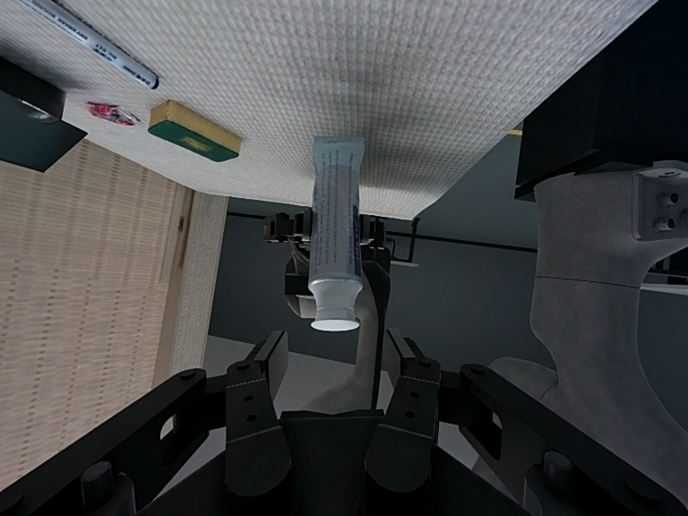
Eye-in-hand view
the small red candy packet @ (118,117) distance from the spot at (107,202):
47 cm.
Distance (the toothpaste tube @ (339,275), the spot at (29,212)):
87 cm.
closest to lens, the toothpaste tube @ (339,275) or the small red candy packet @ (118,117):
The toothpaste tube.
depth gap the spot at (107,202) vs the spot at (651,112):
41 cm.
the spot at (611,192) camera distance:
32 cm.
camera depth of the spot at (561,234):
36 cm.
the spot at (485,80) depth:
22 cm.
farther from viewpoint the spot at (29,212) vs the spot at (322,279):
The spot at (29,212).
